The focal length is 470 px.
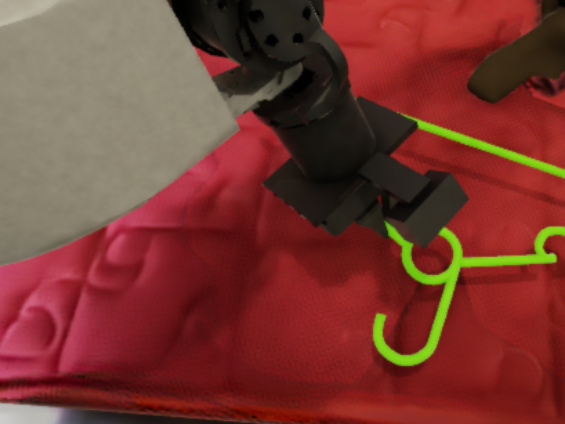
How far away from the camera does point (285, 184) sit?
34.2 centimetres

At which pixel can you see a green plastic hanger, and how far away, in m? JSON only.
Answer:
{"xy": [542, 257], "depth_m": 0.348}

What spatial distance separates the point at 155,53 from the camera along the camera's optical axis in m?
0.214

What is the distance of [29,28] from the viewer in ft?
0.618

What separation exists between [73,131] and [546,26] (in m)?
0.477

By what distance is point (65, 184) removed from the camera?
21.8cm

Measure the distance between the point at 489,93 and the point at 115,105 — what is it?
39.0 centimetres

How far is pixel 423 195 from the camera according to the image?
260 millimetres

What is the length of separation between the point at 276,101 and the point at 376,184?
3.03 inches

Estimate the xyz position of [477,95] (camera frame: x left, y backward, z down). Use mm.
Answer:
(-218, -470, -129)

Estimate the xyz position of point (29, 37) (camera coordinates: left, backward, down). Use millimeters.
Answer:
(79, -190, -61)

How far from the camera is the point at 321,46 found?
0.792 feet

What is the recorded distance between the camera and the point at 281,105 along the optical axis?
11.15 inches

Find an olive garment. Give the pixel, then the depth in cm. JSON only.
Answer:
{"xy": [561, 40], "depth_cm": 44.6}

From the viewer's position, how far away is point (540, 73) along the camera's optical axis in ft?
1.518
